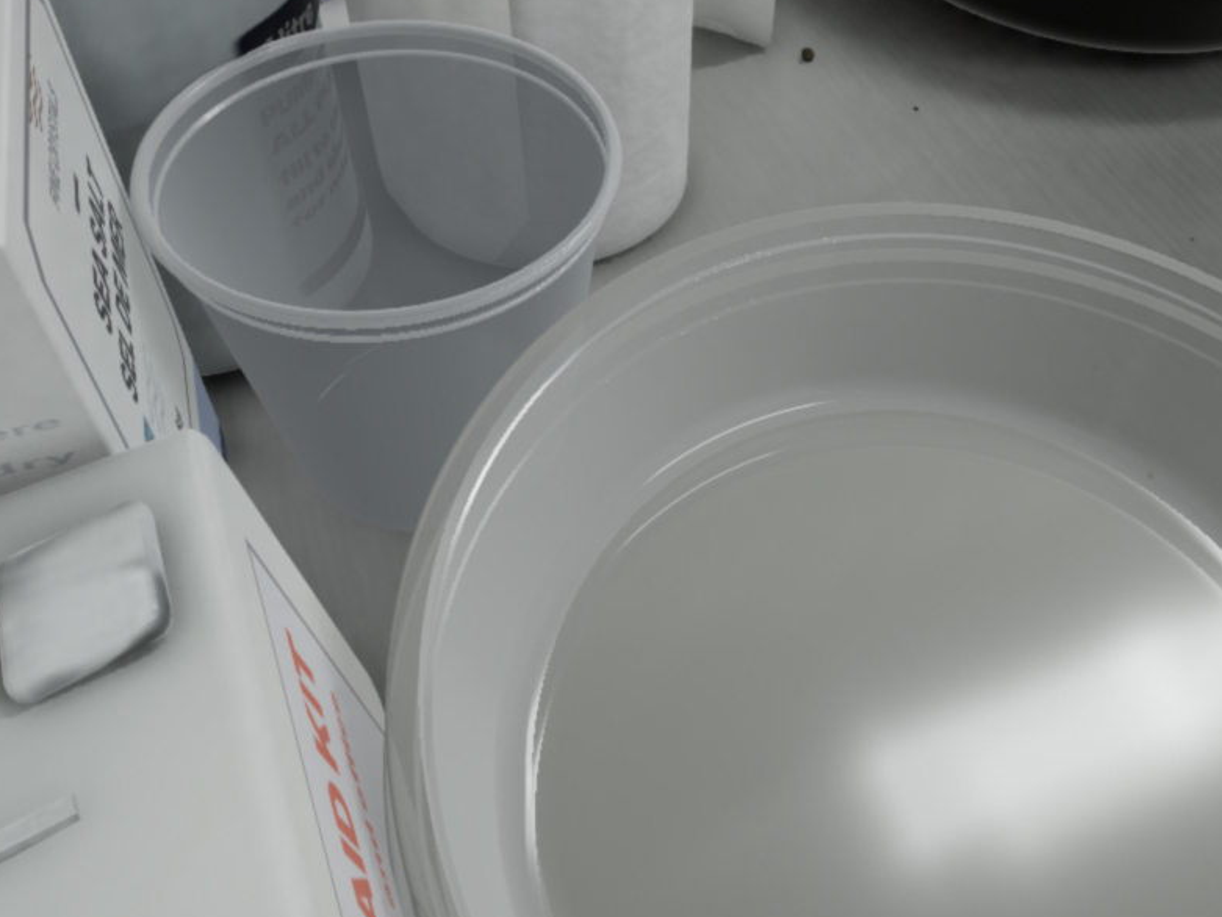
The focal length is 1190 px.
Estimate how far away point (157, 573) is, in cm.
18.1
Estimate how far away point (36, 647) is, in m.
0.173
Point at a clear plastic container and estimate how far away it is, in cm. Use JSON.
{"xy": [431, 208], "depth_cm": 36.2}
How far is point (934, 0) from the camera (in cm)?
56.3
